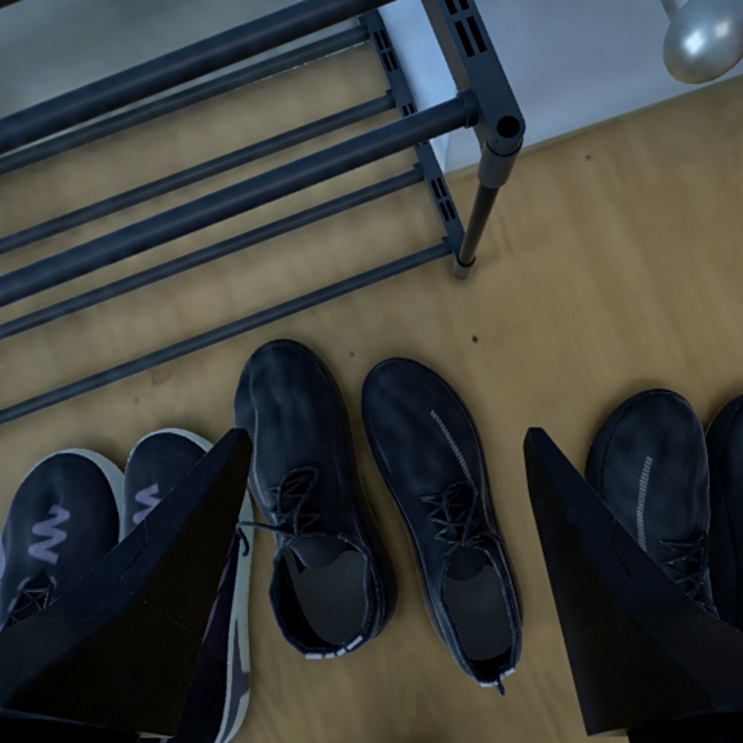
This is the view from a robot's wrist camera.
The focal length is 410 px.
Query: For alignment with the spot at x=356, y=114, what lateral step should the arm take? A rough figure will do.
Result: 4 cm left.
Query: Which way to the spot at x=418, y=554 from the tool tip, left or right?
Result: Right, that's it.
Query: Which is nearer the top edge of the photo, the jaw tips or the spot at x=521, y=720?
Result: The jaw tips are closer to the top edge than the spot at x=521, y=720.
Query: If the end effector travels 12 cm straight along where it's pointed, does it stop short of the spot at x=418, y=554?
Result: Nope.
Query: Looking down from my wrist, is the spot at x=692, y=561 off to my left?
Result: Nope.
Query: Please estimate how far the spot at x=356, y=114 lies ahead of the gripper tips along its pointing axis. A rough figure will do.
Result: About 35 cm along the axis.
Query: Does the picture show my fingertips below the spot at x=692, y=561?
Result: Nope.
